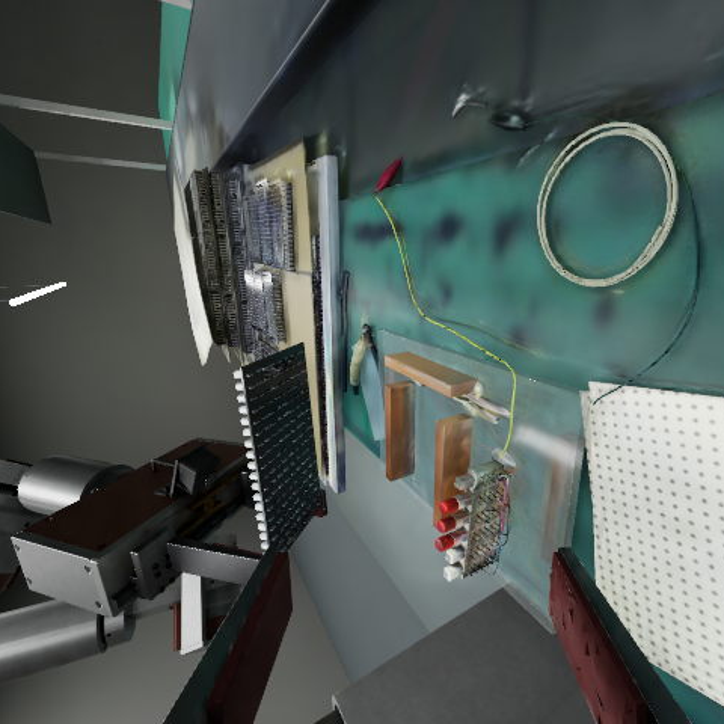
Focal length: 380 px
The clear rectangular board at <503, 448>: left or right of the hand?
right
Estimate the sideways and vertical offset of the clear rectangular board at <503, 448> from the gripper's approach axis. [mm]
right 70 millimetres and down 38 millimetres
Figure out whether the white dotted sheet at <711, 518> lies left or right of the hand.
right
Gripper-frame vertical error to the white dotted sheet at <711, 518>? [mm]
down 32 millimetres
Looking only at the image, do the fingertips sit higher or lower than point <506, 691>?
higher
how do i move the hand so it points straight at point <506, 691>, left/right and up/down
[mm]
right 99 millimetres and down 329 millimetres
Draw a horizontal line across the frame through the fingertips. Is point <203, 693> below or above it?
below
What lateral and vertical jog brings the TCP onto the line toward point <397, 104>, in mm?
left 14 millimetres and up 272 millimetres
